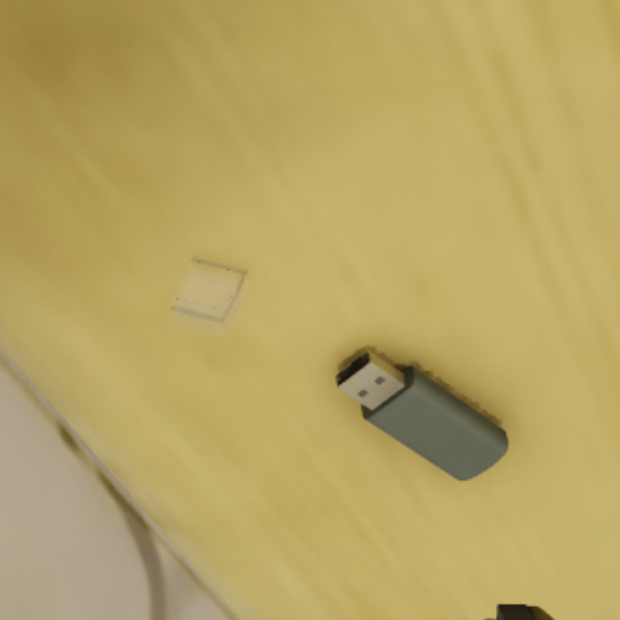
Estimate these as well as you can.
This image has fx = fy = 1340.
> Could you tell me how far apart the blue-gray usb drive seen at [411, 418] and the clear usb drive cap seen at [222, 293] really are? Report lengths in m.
0.064 m
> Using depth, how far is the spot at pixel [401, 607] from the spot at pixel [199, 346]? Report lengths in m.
0.124 m
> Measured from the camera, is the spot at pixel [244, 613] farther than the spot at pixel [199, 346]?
yes
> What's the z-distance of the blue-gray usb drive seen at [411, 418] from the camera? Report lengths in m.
0.347 m
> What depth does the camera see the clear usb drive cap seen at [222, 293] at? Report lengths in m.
0.317 m
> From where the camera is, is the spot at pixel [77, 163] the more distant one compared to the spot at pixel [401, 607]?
no
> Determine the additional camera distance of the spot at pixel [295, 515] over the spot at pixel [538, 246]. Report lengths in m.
0.060 m
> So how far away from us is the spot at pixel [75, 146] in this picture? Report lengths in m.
0.296 m
